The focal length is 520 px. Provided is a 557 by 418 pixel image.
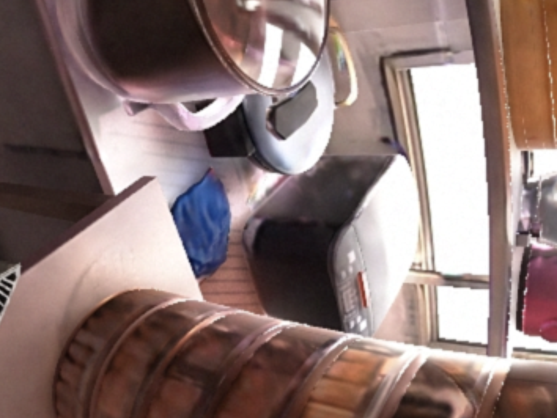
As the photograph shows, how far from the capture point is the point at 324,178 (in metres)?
0.971

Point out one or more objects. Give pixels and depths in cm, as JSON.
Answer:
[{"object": "steel stock pot", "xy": [153, 43], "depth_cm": 49.8}, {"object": "cookware", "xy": [274, 36], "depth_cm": 51.7}]

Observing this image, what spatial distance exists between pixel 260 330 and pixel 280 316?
0.538 m

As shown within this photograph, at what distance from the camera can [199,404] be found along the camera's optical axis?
0.377 metres

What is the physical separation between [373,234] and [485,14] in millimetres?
414

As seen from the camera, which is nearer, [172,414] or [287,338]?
[172,414]

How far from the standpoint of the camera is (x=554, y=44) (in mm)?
574

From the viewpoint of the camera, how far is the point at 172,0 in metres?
0.455

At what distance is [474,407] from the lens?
0.999 ft

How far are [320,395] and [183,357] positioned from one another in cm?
12.4

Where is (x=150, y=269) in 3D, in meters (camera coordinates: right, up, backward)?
(-0.140, -0.069, -0.565)

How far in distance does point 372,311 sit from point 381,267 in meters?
0.079

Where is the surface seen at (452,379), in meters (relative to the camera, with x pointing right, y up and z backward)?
(0.120, -0.117, -0.334)

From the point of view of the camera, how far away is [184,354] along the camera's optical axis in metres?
0.416

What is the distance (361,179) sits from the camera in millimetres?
929

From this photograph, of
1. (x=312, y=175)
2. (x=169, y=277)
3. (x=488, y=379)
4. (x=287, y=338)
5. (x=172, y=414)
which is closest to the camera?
(x=488, y=379)

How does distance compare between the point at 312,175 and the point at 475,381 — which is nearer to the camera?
the point at 475,381

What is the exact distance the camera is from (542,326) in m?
0.822
